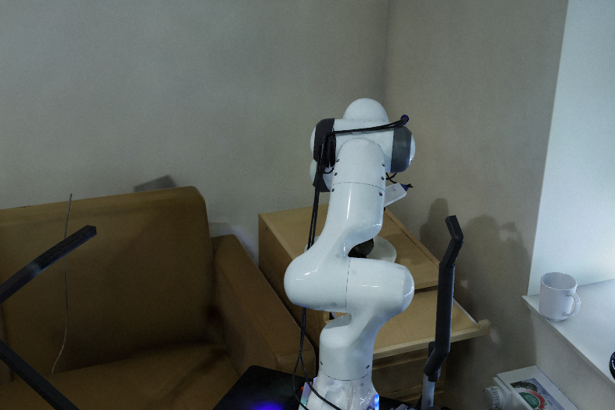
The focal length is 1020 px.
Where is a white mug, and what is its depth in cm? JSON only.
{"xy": [557, 305], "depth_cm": 257.7}
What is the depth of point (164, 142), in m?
3.10
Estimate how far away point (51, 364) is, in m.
2.82
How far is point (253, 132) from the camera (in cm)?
321.3
